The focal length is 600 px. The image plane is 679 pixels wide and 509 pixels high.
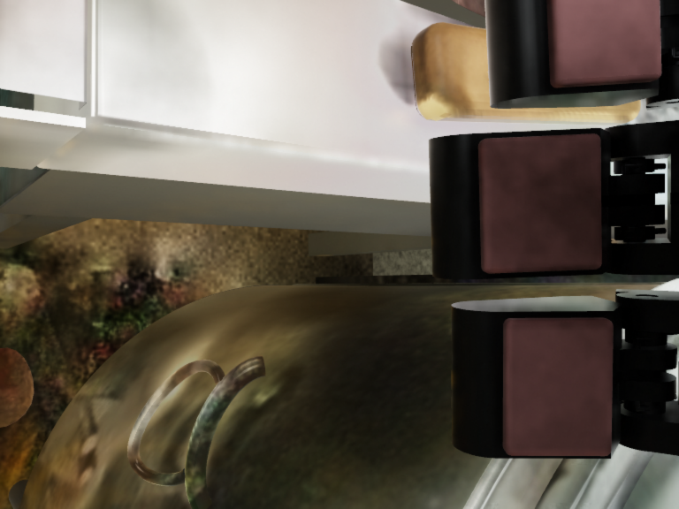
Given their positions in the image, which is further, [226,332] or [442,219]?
[226,332]

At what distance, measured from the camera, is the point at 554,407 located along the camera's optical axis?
0.10 meters

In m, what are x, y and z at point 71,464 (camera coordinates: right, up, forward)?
(-0.221, -0.173, 0.497)

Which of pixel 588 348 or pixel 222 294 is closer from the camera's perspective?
pixel 588 348

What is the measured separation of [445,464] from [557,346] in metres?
0.15

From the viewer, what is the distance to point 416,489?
23.6 cm

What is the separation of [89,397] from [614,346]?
0.55 metres

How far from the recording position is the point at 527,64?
0.10 meters

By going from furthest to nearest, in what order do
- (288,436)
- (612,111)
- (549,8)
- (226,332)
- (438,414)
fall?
(226,332)
(288,436)
(438,414)
(612,111)
(549,8)

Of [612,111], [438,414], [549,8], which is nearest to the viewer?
[549,8]

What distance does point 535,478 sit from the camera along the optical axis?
229 mm

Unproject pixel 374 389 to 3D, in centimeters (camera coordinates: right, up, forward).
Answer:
(1.8, -6.9, 30.8)

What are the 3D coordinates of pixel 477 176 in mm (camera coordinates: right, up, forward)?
(24, 14, 107)

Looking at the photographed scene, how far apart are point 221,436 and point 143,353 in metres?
0.23

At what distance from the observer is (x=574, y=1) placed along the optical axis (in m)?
0.10

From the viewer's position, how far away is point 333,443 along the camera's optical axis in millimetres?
289

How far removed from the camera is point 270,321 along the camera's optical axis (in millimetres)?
482

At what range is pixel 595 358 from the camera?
0.10m

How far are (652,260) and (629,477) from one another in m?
0.16

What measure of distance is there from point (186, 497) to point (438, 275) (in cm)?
28.3

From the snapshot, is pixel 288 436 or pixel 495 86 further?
pixel 288 436

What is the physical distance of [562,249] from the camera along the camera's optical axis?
10.5 centimetres
